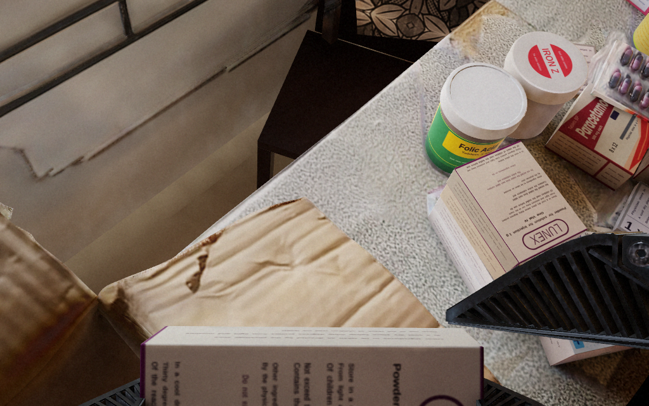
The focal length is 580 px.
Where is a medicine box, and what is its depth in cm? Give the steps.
Location: (499, 210)
Edge pixels: (477, 229), (550, 179)
Apparent span = √((550 − 477)² + (229 − 179)²) = 88 px
Actual span ≈ 7.9 cm
Depth = focal length × actual span ÷ apparent span = 580 × 7.9 ÷ 88 = 52.1 cm
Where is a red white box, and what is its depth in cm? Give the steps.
Location: (604, 134)
Edge pixels: (565, 113), (639, 162)
Apparent span = √((639 − 565)² + (162 − 113)²) = 89 px
Actual span ≈ 9.1 cm
Depth = focal length × actual span ÷ apparent span = 580 × 9.1 ÷ 89 = 59.3 cm
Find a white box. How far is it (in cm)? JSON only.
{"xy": [467, 250], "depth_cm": 54.7}
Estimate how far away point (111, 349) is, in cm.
33.7
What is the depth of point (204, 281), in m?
0.32
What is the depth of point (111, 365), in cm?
35.0
